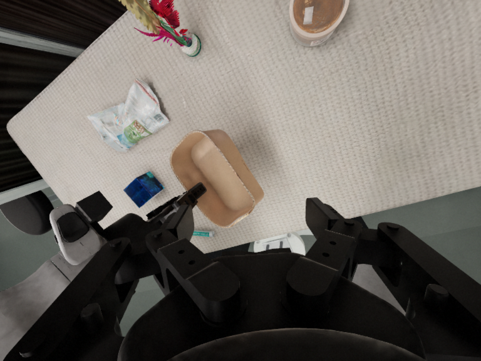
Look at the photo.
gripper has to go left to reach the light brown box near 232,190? Yep.
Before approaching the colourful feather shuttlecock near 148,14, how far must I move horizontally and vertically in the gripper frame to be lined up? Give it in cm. 14 centimeters to the left and 22 centimeters up.
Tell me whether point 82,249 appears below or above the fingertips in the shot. Below.
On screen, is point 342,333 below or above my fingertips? Below.
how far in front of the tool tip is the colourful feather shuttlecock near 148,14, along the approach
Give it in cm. 22 centimeters.
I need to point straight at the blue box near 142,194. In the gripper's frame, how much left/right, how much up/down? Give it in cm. 25 centimeters to the left and 11 centimeters down.
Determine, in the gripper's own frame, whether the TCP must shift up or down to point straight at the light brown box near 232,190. Down.
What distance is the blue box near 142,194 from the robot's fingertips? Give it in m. 0.44 meters.
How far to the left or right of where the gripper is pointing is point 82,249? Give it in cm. 18 centimeters to the left.
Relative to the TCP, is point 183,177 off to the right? Nope.
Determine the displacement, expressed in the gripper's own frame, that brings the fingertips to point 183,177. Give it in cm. 11 centimeters to the left, 3 centimeters down and 21 centimeters forward.
